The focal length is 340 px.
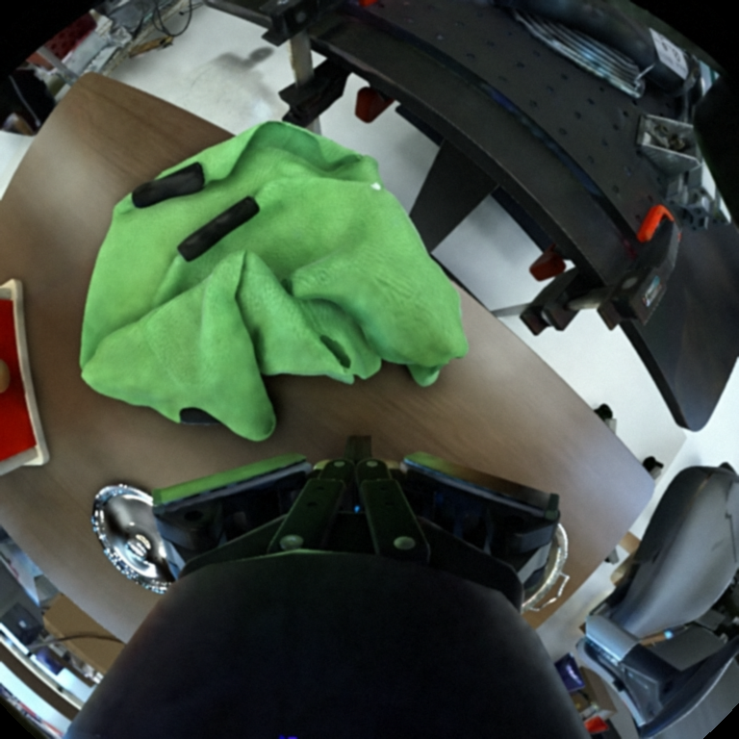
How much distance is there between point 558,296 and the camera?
0.215 metres

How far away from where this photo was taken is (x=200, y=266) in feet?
0.552

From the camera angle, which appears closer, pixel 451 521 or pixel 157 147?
pixel 451 521

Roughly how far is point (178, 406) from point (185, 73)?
132.9 cm

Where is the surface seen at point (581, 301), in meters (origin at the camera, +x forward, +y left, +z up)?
(0.195, -0.141, 0.045)

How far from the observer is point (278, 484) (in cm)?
11.2

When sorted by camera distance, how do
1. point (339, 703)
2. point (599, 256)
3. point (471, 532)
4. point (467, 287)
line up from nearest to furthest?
1. point (339, 703)
2. point (471, 532)
3. point (599, 256)
4. point (467, 287)

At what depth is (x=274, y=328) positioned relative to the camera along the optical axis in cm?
14.7

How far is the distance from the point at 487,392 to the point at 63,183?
34.0 centimetres

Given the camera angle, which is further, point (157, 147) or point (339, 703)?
point (157, 147)

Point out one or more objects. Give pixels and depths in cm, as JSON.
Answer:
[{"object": "green cloth", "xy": [213, 245], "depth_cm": 16.5}]

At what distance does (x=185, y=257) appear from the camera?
0.527 feet

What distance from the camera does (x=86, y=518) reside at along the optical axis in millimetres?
190

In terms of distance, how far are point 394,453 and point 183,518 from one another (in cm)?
12.9

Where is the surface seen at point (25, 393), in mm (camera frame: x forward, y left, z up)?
(167, 262, -18)

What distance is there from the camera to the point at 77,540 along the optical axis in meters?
0.193

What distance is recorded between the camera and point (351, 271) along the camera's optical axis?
0.131 m

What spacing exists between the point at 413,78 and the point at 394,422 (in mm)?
215
